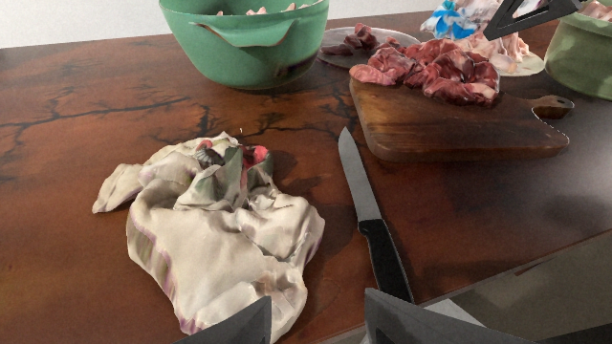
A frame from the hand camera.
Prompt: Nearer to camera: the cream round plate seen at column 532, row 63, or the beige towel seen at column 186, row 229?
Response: the beige towel

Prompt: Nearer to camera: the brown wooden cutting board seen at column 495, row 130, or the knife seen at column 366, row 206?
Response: the knife

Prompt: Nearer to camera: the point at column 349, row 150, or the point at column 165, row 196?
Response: the point at column 165, row 196

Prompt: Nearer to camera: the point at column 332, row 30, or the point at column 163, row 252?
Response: the point at column 163, row 252

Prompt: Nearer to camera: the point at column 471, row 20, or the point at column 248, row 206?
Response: the point at column 248, row 206

